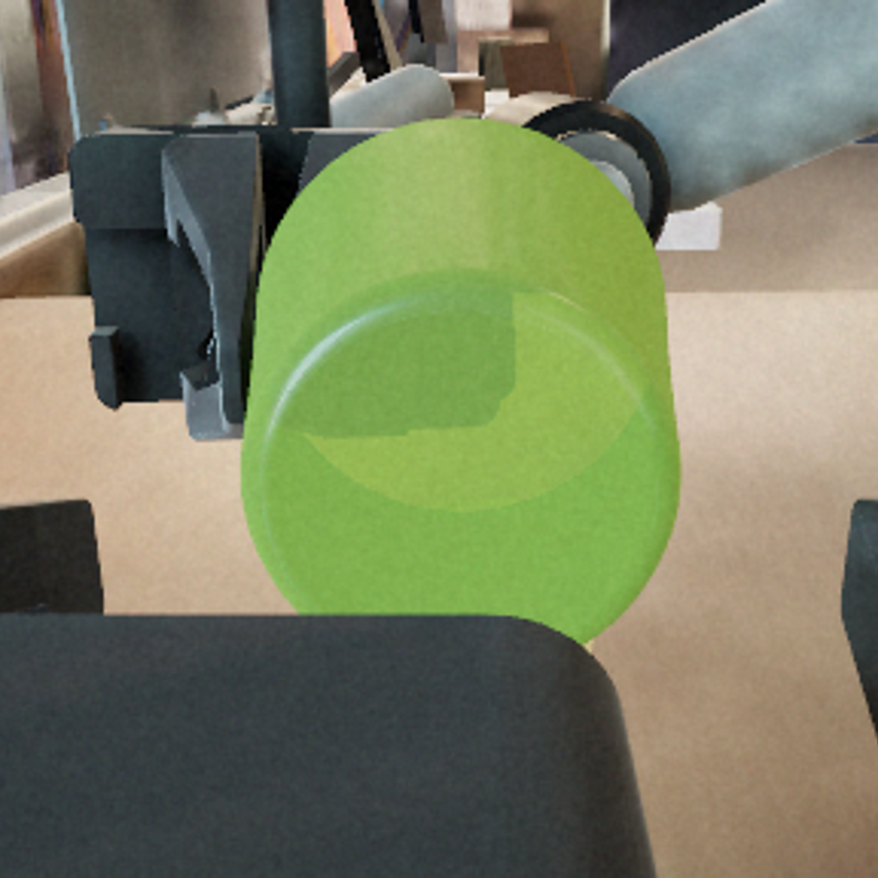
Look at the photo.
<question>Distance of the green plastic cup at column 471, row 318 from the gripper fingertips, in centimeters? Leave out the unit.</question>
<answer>2.8</answer>
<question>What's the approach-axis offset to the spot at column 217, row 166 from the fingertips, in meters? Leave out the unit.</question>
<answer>0.122</answer>
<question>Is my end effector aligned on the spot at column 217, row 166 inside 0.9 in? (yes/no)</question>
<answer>No</answer>
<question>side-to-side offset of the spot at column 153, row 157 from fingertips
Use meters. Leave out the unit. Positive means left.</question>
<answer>0.069</answer>
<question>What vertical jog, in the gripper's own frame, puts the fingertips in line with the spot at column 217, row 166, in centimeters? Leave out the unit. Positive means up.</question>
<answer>2.6</answer>
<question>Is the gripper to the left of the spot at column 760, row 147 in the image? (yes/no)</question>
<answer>Yes</answer>
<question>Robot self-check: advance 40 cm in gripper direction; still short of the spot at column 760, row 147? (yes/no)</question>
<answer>No</answer>
